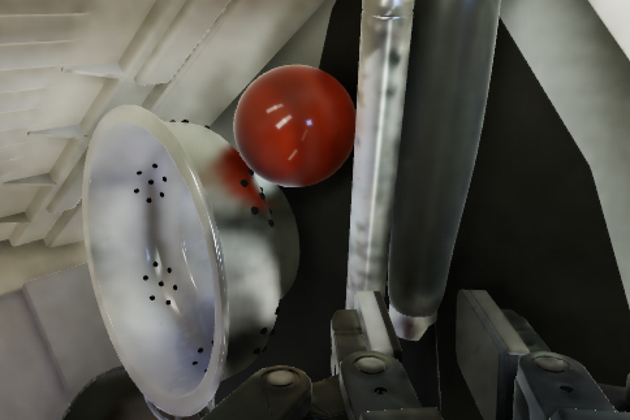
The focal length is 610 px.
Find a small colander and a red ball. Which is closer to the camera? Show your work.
Small colander: at (165, 304), depth ≈ 24.2 cm
Red ball: at (302, 125), depth ≈ 17.1 cm
Compare the depths: 17.1 < 24.2
Answer: red ball
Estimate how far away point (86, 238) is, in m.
0.238
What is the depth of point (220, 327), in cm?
16.2
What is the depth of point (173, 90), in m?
0.209
